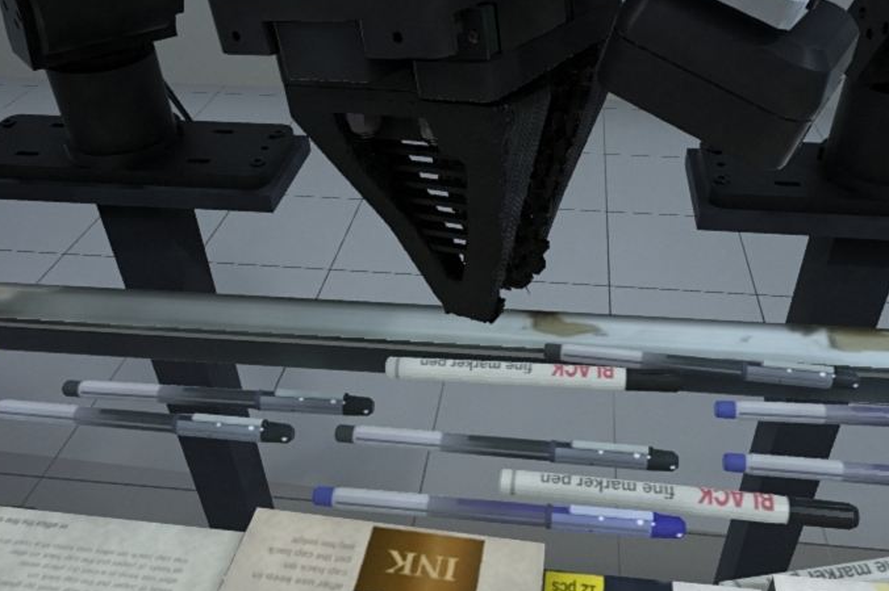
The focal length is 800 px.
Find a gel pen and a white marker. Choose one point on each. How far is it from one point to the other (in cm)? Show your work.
Gel pen: at (362, 434), depth ≈ 32.8 cm
White marker: at (576, 373), depth ≈ 35.4 cm
Offset across the image ≈ 9.3 cm
Depth offset = 35.4 − 32.8 = 2.6 cm
Distance = √(offset across the image² + depth offset²) = √(9.3² + 2.6²) = 9.7 cm
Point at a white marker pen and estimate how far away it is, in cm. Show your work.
Location: (658, 494)
Opposite edges: (498, 481), (787, 510)
Size in the image = √((787 − 498)² + (510 − 481)²) = 290 px
Actual size ≈ 10.7 cm
Distance = focal length × actual size ÷ size in the image = 800 × 10.7 ÷ 290 = 29.5 cm
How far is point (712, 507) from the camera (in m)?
0.297
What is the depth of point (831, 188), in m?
0.452
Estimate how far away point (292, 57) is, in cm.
17.2
